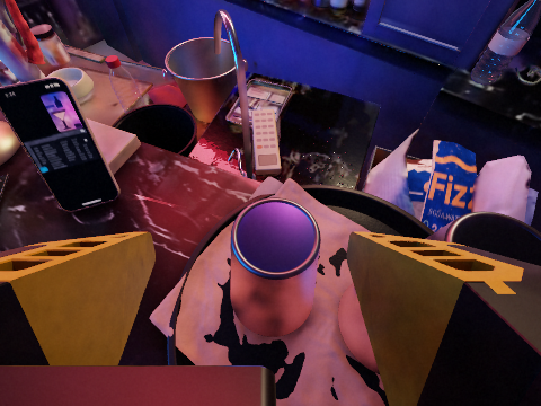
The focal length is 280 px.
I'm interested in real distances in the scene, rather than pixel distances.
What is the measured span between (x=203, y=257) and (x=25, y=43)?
0.286 metres

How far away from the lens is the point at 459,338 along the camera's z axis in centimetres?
5.6

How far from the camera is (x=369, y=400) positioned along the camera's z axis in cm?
24.9

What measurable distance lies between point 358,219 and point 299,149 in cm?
23.4

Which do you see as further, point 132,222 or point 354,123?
point 354,123

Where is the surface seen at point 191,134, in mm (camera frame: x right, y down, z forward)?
(-183, -156, 631)

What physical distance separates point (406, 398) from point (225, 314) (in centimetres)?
23.6

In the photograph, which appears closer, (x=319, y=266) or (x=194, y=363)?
(x=194, y=363)

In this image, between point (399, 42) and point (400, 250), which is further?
point (399, 42)

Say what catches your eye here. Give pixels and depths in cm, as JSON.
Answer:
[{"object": "black phone", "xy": [55, 105], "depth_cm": 30.1}, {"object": "smaller silver shaker tin", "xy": [287, 271], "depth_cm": 17.0}, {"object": "silver tap", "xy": [230, 31], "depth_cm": 27.9}, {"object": "clear bottle", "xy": [491, 56], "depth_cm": 86.0}]

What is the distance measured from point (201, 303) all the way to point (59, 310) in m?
0.241

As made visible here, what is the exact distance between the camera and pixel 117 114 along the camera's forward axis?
31.92 inches

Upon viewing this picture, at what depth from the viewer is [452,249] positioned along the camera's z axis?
0.266 feet

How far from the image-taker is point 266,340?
27.5 cm

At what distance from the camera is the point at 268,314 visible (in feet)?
0.723

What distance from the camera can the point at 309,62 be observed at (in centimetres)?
134.5

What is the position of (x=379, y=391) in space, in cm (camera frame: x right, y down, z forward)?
(9.8, 17.1, 25.5)

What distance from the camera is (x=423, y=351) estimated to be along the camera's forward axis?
6.8 cm
